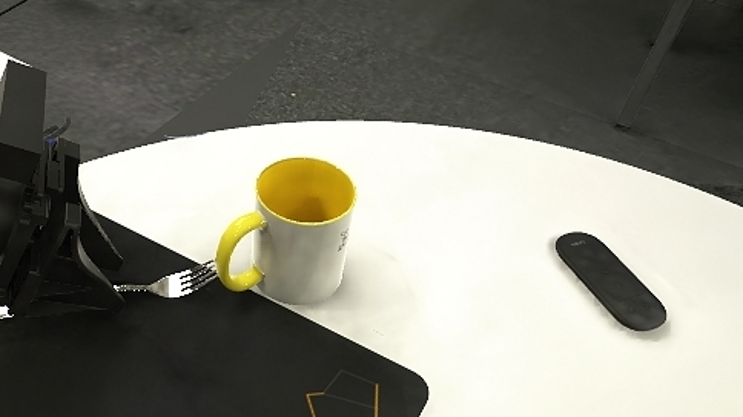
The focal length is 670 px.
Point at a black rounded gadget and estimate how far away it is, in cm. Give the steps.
Position in the image: (590, 250)
Endpoints: (562, 234), (656, 327)
Apparent size = sqrt((656 - 562)^2 + (327 - 234)^2) = 132 px
True size: about 11.9 cm
Distance = focal length * true size / apparent size = 670 * 11.9 / 132 = 60.4 cm
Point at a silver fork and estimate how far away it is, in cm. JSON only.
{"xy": [166, 287], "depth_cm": 56.6}
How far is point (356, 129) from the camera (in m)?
0.764
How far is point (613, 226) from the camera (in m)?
0.682
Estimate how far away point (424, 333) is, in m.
0.561
